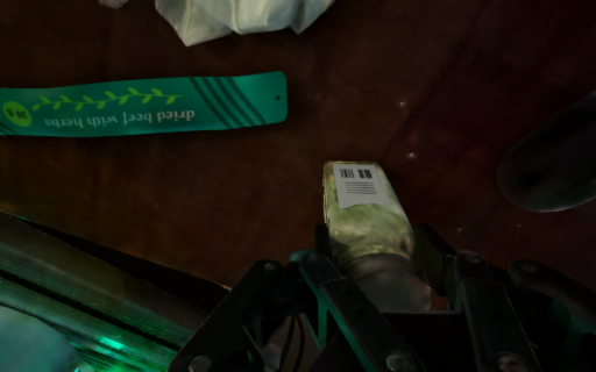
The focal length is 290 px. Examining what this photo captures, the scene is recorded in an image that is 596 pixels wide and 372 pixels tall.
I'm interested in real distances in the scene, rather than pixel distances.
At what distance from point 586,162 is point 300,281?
18.9 cm

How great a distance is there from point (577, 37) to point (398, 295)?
18.8cm

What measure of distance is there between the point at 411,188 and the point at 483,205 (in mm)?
62

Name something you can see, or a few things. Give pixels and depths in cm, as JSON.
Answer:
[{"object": "long teal strip", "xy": [110, 101], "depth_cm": 18.9}]

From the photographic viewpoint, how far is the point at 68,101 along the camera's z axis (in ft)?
0.625

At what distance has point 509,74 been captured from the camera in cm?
18.2

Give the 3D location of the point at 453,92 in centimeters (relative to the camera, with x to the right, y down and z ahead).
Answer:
(10.3, -6.2, 18.9)

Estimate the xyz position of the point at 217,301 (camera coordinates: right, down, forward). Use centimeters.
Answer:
(-12.2, 17.4, 43.1)

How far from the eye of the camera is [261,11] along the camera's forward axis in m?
0.156

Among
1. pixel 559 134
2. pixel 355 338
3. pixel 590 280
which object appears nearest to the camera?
pixel 355 338

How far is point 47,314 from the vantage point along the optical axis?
0.996ft

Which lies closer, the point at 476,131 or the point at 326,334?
the point at 326,334

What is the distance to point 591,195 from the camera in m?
0.183

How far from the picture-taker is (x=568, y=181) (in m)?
0.178

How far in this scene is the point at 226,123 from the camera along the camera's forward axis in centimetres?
19.5

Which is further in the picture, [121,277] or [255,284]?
[121,277]

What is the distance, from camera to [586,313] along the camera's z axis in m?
0.089

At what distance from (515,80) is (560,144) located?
4.9 cm
